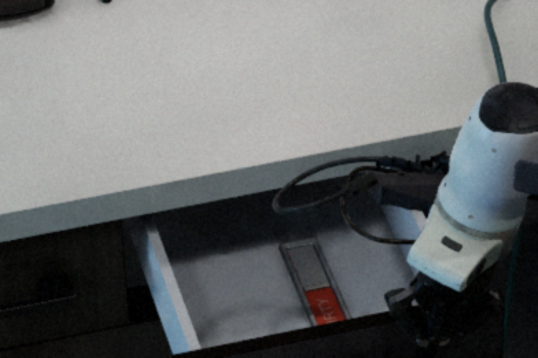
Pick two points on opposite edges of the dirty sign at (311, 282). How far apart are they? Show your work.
True size ~ 4.7 cm
Opposite edges: (296, 289), (332, 274)
Apparent size = sqrt((332 - 296)**2 + (289 - 274)**2) = 39 px
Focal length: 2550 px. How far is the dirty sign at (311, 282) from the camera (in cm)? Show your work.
Distance = focal length * true size / apparent size = 2550 * 4.7 / 39 = 307.3 cm
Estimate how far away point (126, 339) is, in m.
2.943
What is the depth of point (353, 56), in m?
2.965
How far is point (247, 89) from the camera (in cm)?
292.5
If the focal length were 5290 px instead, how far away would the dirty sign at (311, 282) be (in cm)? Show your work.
Distance = focal length * true size / apparent size = 5290 * 4.7 / 39 = 637.5 cm
